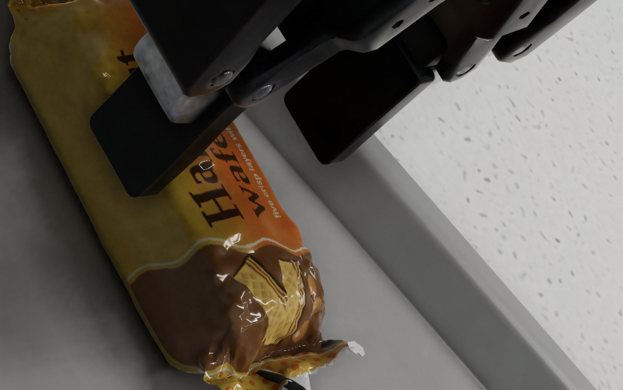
Find the distance between the point at <20, 368> and the camera. Use millimetres. Return JSON.

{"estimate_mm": 336}

What's the depth to the point at <453, 35>? Use millimetres. Return JSON.

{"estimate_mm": 366}

If I'm looking through this camera, how far away is the point at <38, 280>? Use millimetres. Return JSON.

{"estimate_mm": 354}

Tell me: the point at <474, 275> or the point at <299, 49>, which is nearer the camera? Return JSON.

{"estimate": "point at <299, 49>"}

